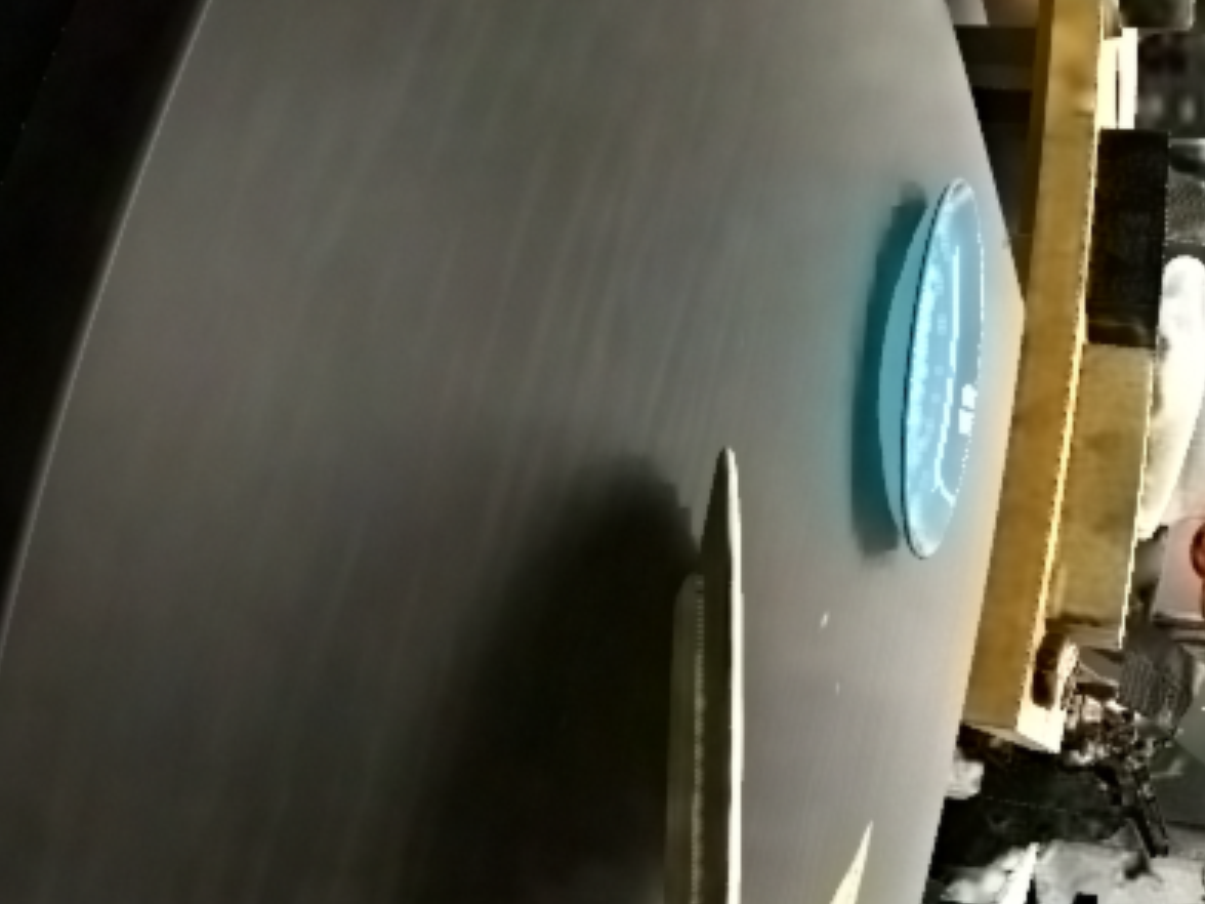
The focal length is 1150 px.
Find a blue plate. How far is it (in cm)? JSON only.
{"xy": [945, 315], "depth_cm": 31.8}
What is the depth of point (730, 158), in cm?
17.4
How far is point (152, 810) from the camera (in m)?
0.077
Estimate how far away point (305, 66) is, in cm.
8.9
